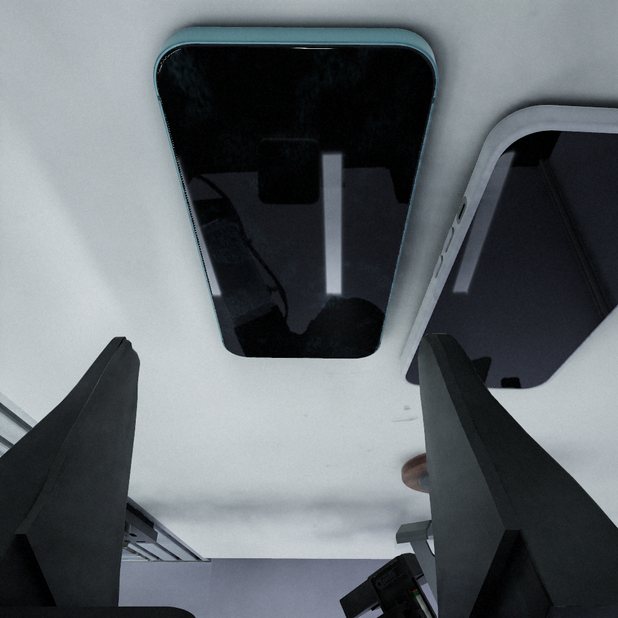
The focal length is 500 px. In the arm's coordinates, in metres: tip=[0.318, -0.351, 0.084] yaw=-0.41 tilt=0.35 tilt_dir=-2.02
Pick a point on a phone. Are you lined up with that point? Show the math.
Phone: at (303, 197)
Where the gripper would land: (285, 275)
Error right in the picture ≈ 0.007 m
Error up in the picture ≈ 0.038 m
Picture right, in the arm's axes = (cos(yaw), sin(yaw)) = (cos(-0.41), sin(-0.41)) = (0.917, -0.399)
Picture up, in the arm's axes = (-sin(yaw), cos(yaw)) = (0.399, 0.917)
Move = error right × picture right + error up × picture up = 0.007 × (0.917, -0.399) + 0.038 × (0.399, 0.917) = (0.022, 0.032) m
Target = tip + move = (0.318, -0.351) + (0.022, 0.032) = (0.340, -0.319) m
Distance to move = √(0.022² + 0.032²) = 0.039 m
Lined up (within 0.02 m)? 0.039 ≥ 0.02, so no
